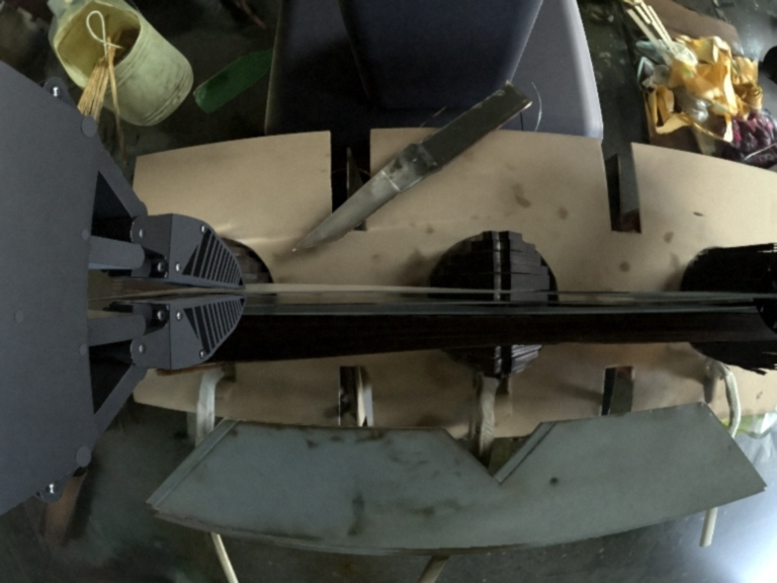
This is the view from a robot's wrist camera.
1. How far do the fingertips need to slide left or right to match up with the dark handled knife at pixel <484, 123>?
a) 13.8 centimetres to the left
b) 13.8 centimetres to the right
b
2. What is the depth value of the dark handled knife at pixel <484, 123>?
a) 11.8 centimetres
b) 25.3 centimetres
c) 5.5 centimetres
b
